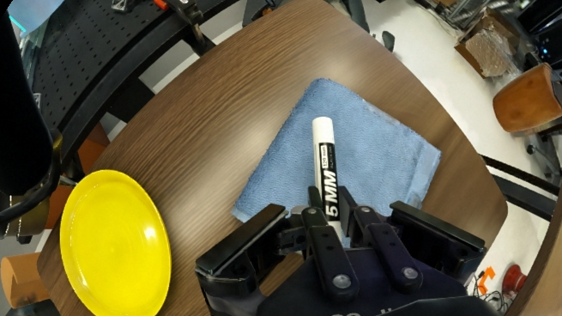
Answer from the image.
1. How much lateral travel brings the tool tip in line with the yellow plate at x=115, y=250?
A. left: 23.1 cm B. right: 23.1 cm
A
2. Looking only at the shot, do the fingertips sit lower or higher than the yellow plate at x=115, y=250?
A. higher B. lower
A
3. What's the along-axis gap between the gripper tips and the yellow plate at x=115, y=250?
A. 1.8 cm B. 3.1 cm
A
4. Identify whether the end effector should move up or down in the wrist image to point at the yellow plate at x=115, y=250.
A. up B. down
B
